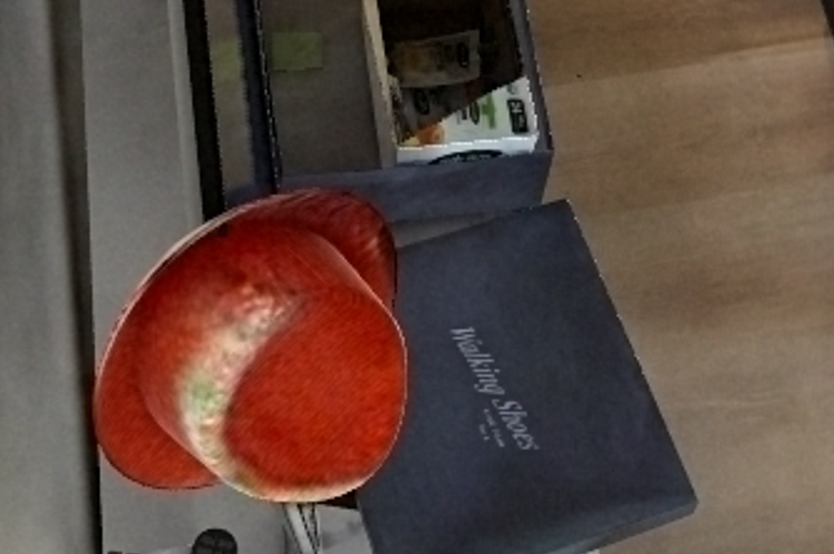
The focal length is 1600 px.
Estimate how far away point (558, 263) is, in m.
1.475
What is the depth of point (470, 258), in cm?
147.4
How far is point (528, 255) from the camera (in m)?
1.478
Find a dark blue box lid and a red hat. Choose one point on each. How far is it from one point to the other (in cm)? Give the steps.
Dark blue box lid: pixel (535, 452), depth ≈ 137.8 cm
Red hat: pixel (268, 323), depth ≈ 92.2 cm
Offset in the image plane ≈ 24.2 cm
Depth offset = 137.8 - 92.2 = 45.6 cm
Distance = √(offset in the image plane² + depth offset²) = √(24.2² + 45.6²) = 51.6 cm
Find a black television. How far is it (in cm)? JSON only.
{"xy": [218, 56], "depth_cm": 110.3}
